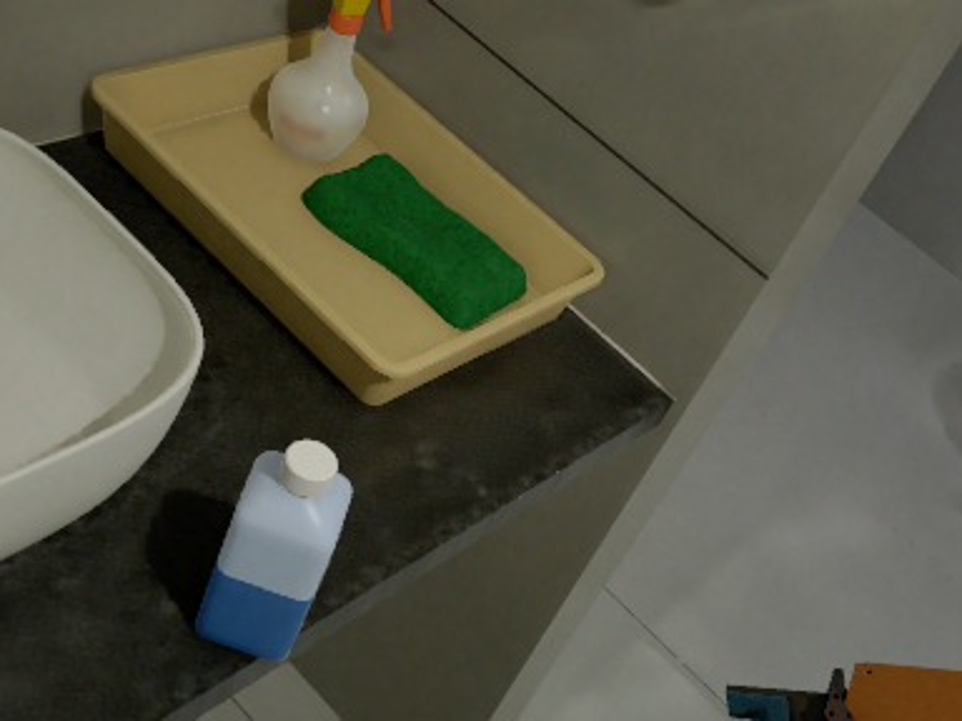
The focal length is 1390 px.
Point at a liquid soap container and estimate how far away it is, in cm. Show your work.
Position in the image: (241, 609)
Opposite edges: (226, 539), (323, 574)
Size in the image = √((323 - 226)² + (574 - 539)²) = 103 px
Actual size ≈ 6.4 cm
Depth = focal length · actual size / size in the image = 1390 · 6.4 / 103 = 86.4 cm
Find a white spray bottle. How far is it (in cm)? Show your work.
Position in the image: (314, 91)
Opposite edges: (318, 48), (318, 159)
Size in the image = 159 - 48 = 111 px
Actual size ≈ 10.6 cm
Depth = focal length · actual size / size in the image = 1390 · 10.6 / 111 = 132.7 cm
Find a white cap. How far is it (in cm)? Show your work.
Position in the image: (319, 466)
Opposite edges: (298, 493), (318, 443)
Size in the image = √((318 - 298)² + (493 - 443)²) = 54 px
Actual size ≈ 3.4 cm
Depth = focal length · actual size / size in the image = 1390 · 3.4 / 54 = 87.5 cm
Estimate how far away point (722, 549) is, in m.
2.314
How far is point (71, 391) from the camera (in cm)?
100.3
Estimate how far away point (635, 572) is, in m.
2.206
